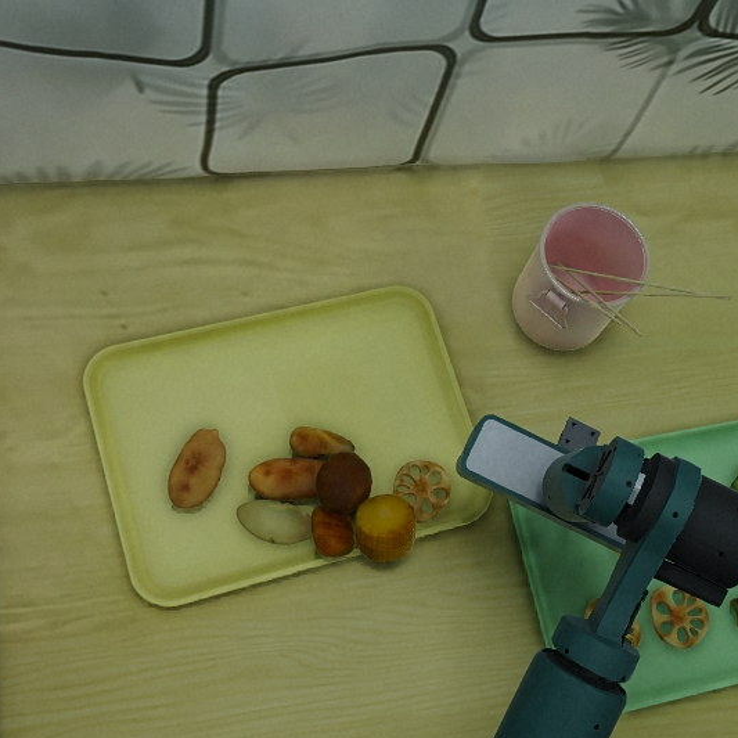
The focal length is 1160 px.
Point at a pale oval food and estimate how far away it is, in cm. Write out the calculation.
Position in the image: (259, 518)
Endpoints: (274, 500), (274, 544)
Apparent size = 544 − 500 = 44 px
Actual size ≈ 3.6 cm
Distance = focal length × actual size / apparent size = 1160 × 3.6 / 44 = 94.9 cm
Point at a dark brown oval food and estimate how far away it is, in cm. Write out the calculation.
Position in the image: (337, 485)
Endpoints: (344, 451), (344, 513)
Apparent size = 513 − 451 = 62 px
Actual size ≈ 5.1 cm
Distance = focal length × actual size / apparent size = 1160 × 5.1 / 62 = 95.4 cm
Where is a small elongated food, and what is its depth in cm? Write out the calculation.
Position in the image: (298, 441)
Endpoints: (289, 441), (350, 441)
Apparent size = 350 − 289 = 61 px
Actual size ≈ 5.1 cm
Distance = focal length × actual size / apparent size = 1160 × 5.1 / 61 = 97.0 cm
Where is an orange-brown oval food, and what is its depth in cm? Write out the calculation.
Position in the image: (201, 459)
Endpoints: (179, 508), (217, 430)
Apparent size = √((217 − 179)² + (508 − 430)²) = 87 px
Actual size ≈ 7.0 cm
Distance = focal length × actual size / apparent size = 1160 × 7.0 / 87 = 93.3 cm
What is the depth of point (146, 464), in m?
0.940
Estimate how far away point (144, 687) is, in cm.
88.6
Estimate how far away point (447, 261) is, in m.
1.060
